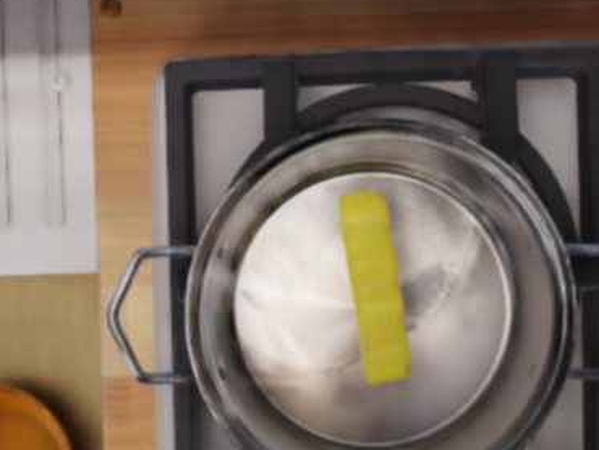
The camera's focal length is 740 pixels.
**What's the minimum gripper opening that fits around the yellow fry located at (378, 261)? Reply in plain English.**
Probably around 0.5 inches.

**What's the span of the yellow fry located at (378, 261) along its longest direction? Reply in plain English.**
2.1 inches, roughly.

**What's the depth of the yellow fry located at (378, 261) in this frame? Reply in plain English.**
I'd estimate 8.0 inches.

